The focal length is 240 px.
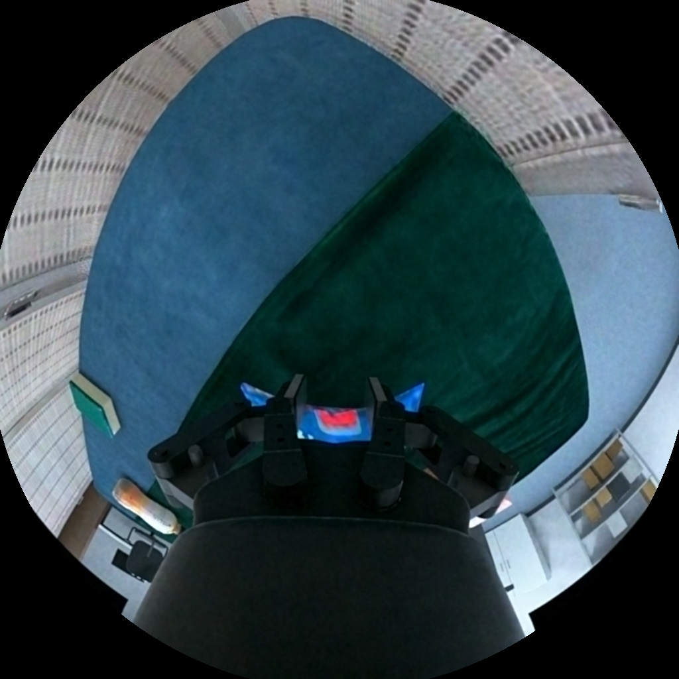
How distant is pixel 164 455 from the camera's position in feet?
0.203

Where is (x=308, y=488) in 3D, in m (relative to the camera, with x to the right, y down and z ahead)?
(-0.009, 0.043, 0.060)

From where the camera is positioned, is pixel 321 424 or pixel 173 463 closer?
pixel 173 463

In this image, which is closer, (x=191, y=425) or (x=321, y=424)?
(x=191, y=425)

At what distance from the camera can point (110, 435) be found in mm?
229

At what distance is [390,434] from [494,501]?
0.162 ft

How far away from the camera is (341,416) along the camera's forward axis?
0.145 metres

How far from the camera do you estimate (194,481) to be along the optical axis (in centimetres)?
6.2

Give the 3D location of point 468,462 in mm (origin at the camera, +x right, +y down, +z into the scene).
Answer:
(46, 44, 70)

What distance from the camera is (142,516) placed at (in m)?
0.316

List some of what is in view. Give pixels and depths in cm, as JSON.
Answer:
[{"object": "drink bottle", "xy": [132, 495], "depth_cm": 31.7}]

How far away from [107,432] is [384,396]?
1.329 feet

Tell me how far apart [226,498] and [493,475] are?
0.085 m

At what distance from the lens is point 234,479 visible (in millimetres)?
61

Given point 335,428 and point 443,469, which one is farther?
point 335,428

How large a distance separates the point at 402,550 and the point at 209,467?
76 mm

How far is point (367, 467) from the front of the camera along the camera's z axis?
6.1cm

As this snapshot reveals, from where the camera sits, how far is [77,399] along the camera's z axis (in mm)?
204
